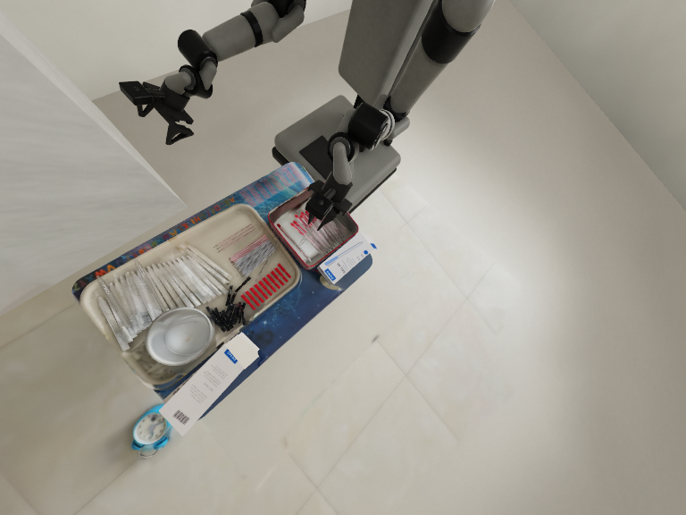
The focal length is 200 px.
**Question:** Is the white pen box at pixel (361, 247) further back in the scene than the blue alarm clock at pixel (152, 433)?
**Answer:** no

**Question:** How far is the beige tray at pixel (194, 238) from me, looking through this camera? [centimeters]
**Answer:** about 49.5 cm

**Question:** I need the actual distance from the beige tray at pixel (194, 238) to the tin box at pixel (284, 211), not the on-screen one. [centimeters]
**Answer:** about 22.5 cm

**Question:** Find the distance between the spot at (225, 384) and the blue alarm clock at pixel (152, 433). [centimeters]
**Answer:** about 66.1 cm

